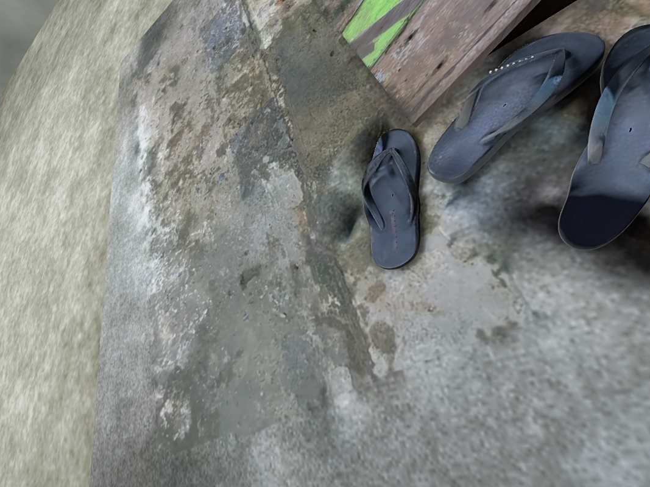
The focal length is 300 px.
Question: Which is nearer in depth, point (594, 35) or point (641, 164)? Tell me briefly.
Answer: Point (641, 164), it seems.

Question: How far is the dark grey flip flop at (389, 203) from point (594, 35) in cm? Tell me briefly.
Answer: Best guess: 37.7 cm.

Question: Give me the difference in range between point (343, 25) and point (516, 101), the first being farther. [cm] Tell me briefly.
Answer: 25.9 cm, approximately.

Question: Camera distance of the dark grey flip flop at (389, 203) in cm? Tell me briefly.
Answer: Somewhere near 56.0 cm.

